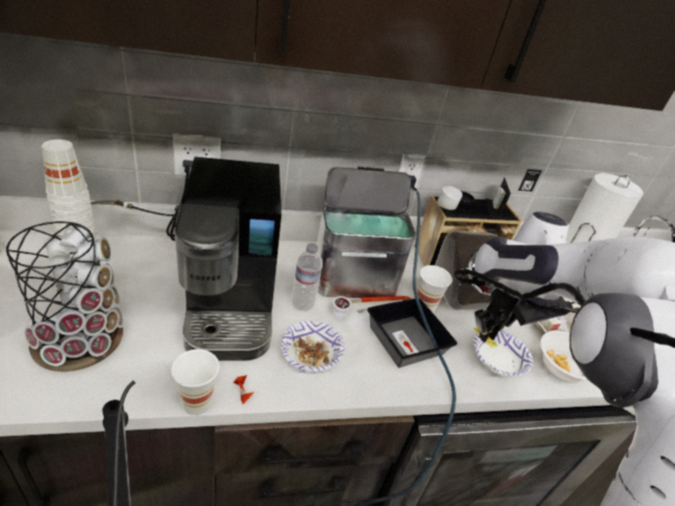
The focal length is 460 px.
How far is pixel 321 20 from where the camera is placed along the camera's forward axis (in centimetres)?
78.6

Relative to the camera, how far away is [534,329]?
4.262 ft

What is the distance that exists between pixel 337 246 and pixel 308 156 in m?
0.296

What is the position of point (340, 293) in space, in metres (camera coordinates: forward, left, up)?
(1.265, -0.008, -0.112)

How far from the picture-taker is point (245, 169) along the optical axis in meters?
1.090

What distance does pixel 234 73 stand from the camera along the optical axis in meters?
1.124

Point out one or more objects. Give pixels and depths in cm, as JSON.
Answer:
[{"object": "coffee pod holder", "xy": [63, 270], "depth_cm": 97.0}, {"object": "grey metal bin", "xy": [371, 206], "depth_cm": 124.4}, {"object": "cabinet drawer", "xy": [387, 433], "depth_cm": 106.7}, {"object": "patterned bowl", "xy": [295, 354], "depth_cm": 109.2}, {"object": "coffee maker drip tray", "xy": [253, 341], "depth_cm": 105.4}]

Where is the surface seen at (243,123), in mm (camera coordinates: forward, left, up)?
(1205, 244, 338)

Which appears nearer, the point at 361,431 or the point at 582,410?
the point at 361,431

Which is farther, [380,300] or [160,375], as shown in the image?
[380,300]

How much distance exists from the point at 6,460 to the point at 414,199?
47.24 inches

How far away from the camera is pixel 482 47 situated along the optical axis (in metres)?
0.858

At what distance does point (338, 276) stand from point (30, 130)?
2.768ft

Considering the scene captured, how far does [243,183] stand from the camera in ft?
3.404

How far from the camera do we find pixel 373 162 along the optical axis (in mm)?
1335

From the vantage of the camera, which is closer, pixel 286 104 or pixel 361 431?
pixel 361 431

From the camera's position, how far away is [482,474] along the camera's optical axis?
1235 mm

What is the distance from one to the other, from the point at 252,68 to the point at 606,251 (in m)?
0.884
